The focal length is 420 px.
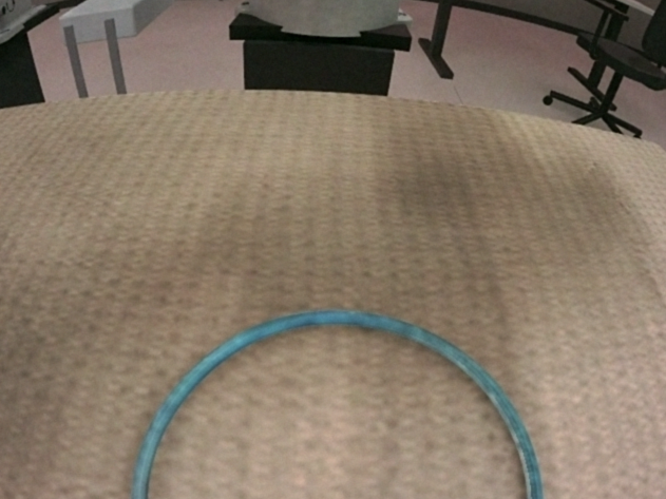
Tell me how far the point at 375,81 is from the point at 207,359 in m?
0.322

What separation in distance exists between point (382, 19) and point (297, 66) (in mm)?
95

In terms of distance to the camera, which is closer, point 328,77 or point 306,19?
point 306,19

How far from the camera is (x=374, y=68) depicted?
0.362m

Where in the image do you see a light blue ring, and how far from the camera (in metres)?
(521, 433), 0.119 metres

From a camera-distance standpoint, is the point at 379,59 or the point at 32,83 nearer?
the point at 379,59

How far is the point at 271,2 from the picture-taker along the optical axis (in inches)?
13.27

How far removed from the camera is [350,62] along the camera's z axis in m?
0.358

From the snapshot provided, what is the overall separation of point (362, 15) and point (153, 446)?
1.200ft

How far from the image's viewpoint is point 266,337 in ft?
0.469

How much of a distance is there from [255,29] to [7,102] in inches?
15.12

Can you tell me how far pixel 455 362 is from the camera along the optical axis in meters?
0.140

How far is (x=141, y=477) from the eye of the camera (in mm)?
101

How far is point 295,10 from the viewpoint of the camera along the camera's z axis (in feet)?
1.079

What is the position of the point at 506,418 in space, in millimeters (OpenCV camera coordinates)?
(58, 57, 124)

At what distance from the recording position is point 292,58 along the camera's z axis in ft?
1.167

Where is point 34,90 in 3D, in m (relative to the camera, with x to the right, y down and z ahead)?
(-0.448, -0.237, 0.477)

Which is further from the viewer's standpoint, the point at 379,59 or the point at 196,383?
the point at 379,59
